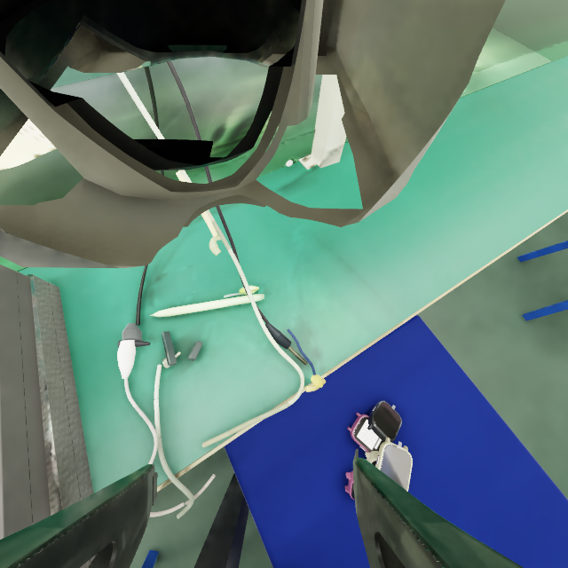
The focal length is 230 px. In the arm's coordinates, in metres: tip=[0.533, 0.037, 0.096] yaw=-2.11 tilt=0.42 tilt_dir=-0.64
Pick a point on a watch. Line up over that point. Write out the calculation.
Watch: at (381, 416)
Where the gripper would land: (267, 413)
Error right in the image ≈ 0.165 m
Error up in the image ≈ -0.014 m
Image right, in the arm's axes = (cos(yaw), sin(yaw)) = (cos(-2.11), sin(-2.11)) = (-0.513, -0.858)
Image up, in the arm's axes = (-sin(yaw), cos(yaw)) = (0.858, -0.513)
Move = error right × image right + error up × image up = 0.165 × (-0.513, -0.858) + (-0.014) × (0.858, -0.513) = (-0.097, -0.134) m
Goal = tip + move = (0.533, 0.037) + (-0.097, -0.134) = (0.436, -0.097) m
Length of the move = √((-0.097)² + (-0.134)²) = 0.165 m
Lined up already (within 0.02 m)? 0.165 ≥ 0.02, so no
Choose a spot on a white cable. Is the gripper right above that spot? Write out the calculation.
White cable: at (232, 253)
Where the gripper would land: (267, 413)
Error right in the image ≈ -0.043 m
Error up in the image ≈ 0.165 m
Image right, in the arm's axes = (cos(yaw), sin(yaw)) = (cos(-2.11), sin(-2.11)) = (-0.513, -0.858)
Image up, in the arm's axes = (-sin(yaw), cos(yaw)) = (0.858, -0.513)
Move = error right × image right + error up × image up = -0.043 × (-0.513, -0.858) + 0.165 × (0.858, -0.513) = (0.164, -0.048) m
Goal = tip + move = (0.533, 0.037) + (0.164, -0.048) = (0.697, -0.011) m
Length of the move = √(0.164² + (-0.048)²) = 0.171 m
Lined up (within 0.02 m)? 0.171 ≥ 0.02, so no
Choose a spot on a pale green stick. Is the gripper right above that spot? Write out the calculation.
Pale green stick: at (234, 302)
Where the gripper would land: (267, 413)
Error right in the image ≈ -0.047 m
Error up in the image ≈ 0.131 m
Image right, in the arm's axes = (cos(yaw), sin(yaw)) = (cos(-2.11), sin(-2.11)) = (-0.513, -0.858)
Image up, in the arm's axes = (-sin(yaw), cos(yaw)) = (0.858, -0.513)
Move = error right × image right + error up × image up = -0.047 × (-0.513, -0.858) + 0.131 × (0.858, -0.513) = (0.137, -0.027) m
Goal = tip + move = (0.533, 0.037) + (0.137, -0.027) = (0.670, 0.010) m
Length of the move = √(0.137² + (-0.027)²) = 0.140 m
Lined up (within 0.02 m)? 0.140 ≥ 0.02, so no
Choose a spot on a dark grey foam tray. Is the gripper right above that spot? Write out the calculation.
Dark grey foam tray: at (68, 434)
Where the gripper would land: (267, 413)
Error right in the image ≈ -0.203 m
Error up in the image ≈ -0.018 m
Image right, in the arm's axes = (cos(yaw), sin(yaw)) = (cos(-2.11), sin(-2.11)) = (-0.513, -0.858)
Image up, in the arm's axes = (-sin(yaw), cos(yaw)) = (0.858, -0.513)
Move = error right × image right + error up × image up = -0.203 × (-0.513, -0.858) + (-0.018) × (0.858, -0.513) = (0.089, 0.183) m
Goal = tip + move = (0.533, 0.037) + (0.089, 0.183) = (0.622, 0.220) m
Length of the move = √(0.089² + 0.183²) = 0.203 m
Lined up (within 0.02 m)? 0.203 ≥ 0.02, so no
